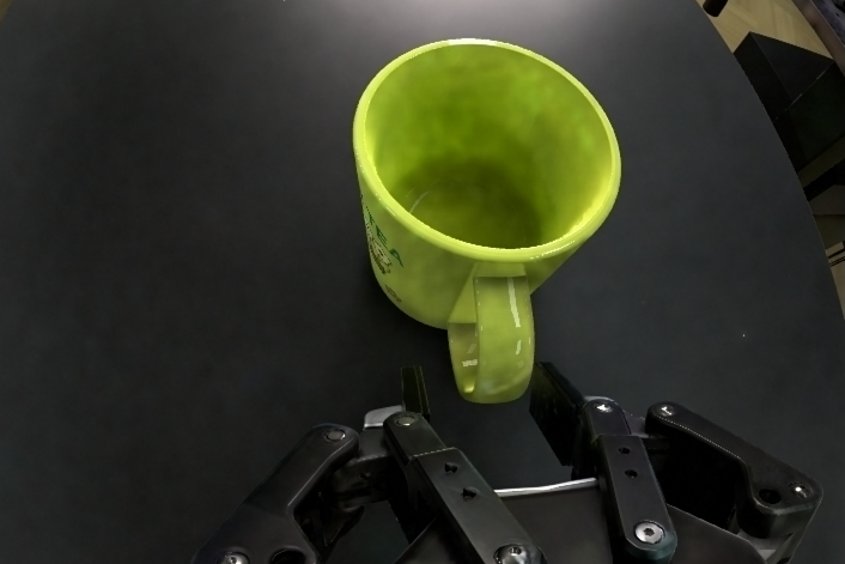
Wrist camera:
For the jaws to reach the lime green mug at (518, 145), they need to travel two centimetres right, nine centimetres up and four centimetres forward.
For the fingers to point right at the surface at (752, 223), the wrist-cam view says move up.
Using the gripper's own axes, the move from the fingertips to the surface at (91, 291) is twenty centimetres left, two centimetres up and six centimetres forward.
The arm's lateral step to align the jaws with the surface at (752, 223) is twenty centimetres right.
